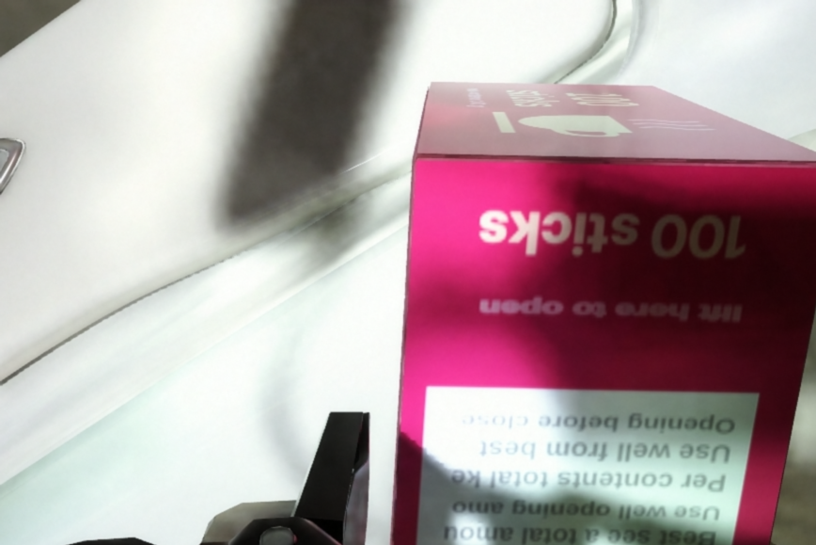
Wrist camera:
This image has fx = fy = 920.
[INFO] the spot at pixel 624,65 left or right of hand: Right
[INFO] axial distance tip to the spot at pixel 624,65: 152 millimeters
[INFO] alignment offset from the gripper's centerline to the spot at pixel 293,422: 82 millimeters to the left and 55 millimeters down
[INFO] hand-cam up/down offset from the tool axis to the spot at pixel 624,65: 60 millimeters up
